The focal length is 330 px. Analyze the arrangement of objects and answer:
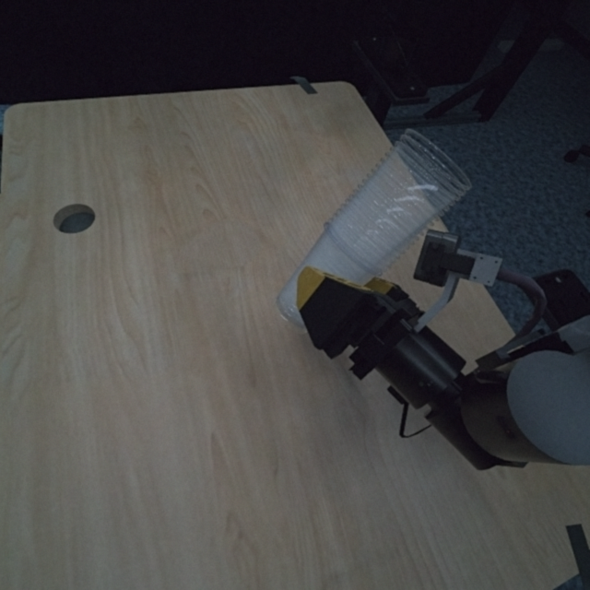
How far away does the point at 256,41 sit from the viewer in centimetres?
131.1

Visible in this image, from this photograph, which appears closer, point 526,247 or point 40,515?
point 40,515

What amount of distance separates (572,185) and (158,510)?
6.763 feet

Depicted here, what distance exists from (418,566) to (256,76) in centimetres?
165.0

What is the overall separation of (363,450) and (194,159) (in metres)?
0.467

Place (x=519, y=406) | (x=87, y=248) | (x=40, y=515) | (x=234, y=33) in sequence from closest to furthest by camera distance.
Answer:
(x=519, y=406) → (x=40, y=515) → (x=87, y=248) → (x=234, y=33)

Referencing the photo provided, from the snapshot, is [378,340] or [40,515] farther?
[40,515]

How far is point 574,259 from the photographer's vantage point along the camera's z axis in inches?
53.68

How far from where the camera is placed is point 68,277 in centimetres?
39.9

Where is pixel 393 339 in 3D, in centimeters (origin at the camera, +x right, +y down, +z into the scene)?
(7.0, 3.2, 23.8)

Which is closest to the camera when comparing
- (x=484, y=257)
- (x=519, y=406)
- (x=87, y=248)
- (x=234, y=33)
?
(x=519, y=406)

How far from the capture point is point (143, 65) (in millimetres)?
1350

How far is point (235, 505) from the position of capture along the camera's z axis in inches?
12.40

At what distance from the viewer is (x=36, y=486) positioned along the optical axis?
30.2 cm

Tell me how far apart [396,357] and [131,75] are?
5.387 feet

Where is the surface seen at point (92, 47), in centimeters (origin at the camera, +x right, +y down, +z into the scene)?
(-76.1, -93.1, 125.7)

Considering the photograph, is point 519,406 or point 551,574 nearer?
point 519,406

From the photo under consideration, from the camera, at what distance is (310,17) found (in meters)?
1.291

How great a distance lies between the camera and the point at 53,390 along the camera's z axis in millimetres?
340

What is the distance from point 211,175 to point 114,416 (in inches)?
13.78

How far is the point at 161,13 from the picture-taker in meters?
1.205

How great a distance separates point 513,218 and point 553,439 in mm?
1554

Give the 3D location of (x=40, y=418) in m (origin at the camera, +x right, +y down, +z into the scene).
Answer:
(-0.249, 0.120, 0.327)
